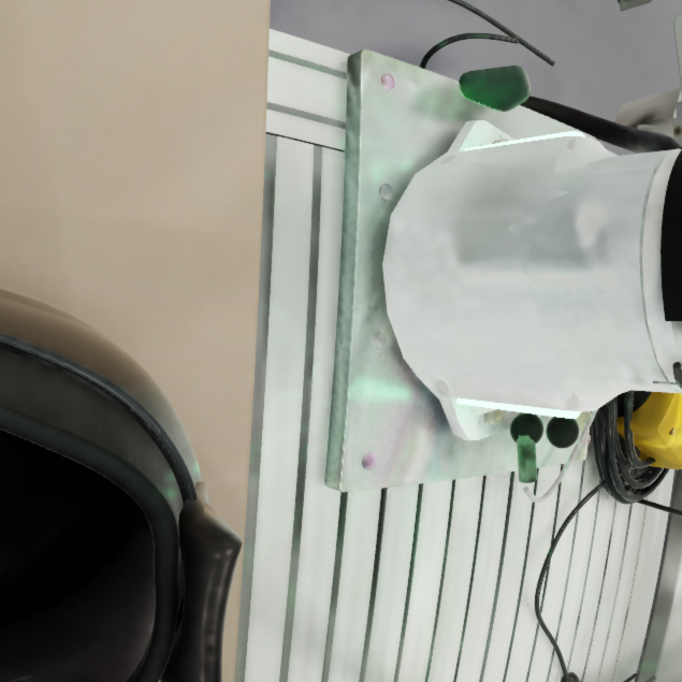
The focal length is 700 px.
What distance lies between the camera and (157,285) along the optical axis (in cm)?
17.4

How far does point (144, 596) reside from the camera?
103 millimetres

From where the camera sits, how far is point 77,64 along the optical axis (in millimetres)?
159

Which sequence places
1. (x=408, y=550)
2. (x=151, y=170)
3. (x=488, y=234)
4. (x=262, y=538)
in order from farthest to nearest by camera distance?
(x=408, y=550)
(x=262, y=538)
(x=488, y=234)
(x=151, y=170)

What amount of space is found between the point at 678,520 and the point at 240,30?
0.721 meters

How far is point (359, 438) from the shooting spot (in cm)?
37.4

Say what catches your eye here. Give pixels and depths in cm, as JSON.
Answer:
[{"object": "cable coil", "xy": [607, 436], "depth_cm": 51.5}]

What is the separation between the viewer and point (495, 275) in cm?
32.1

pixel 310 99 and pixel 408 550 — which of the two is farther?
pixel 408 550

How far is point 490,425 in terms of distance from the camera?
1.350 feet

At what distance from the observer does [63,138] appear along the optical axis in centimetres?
15.8

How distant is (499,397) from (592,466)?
226 millimetres

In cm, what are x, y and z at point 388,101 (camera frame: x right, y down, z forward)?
(3.0, -13.4, 38.0)

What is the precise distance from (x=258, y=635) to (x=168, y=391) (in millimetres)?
233

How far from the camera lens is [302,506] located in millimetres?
371

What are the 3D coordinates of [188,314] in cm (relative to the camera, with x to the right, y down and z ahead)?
(-4.0, -0.7, 18.0)

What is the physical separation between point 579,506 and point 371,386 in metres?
0.243

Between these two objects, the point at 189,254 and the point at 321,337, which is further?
the point at 321,337
